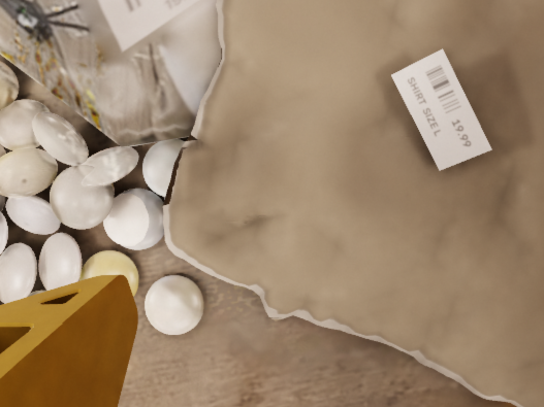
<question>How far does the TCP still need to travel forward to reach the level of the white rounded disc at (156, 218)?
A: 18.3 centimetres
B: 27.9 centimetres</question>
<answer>A</answer>
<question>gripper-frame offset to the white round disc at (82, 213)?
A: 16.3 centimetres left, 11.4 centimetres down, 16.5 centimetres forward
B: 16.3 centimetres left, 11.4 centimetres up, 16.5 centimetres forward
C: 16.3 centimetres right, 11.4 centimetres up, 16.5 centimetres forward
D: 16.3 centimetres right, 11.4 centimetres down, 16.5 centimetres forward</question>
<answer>A</answer>
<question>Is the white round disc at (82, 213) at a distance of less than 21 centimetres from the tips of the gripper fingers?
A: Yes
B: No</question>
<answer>B</answer>
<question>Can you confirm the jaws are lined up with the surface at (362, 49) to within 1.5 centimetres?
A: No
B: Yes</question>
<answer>A</answer>
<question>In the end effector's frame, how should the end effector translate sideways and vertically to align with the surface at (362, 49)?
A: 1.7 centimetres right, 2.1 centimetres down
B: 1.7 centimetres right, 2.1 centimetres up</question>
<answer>A</answer>
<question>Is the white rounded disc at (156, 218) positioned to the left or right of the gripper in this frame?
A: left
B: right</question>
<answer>A</answer>
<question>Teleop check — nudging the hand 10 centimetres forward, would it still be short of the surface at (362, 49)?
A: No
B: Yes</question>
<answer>B</answer>
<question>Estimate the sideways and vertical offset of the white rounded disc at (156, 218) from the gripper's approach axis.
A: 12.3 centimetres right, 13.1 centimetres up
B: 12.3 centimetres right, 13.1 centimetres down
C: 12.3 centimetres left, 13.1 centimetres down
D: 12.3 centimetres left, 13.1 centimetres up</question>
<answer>C</answer>
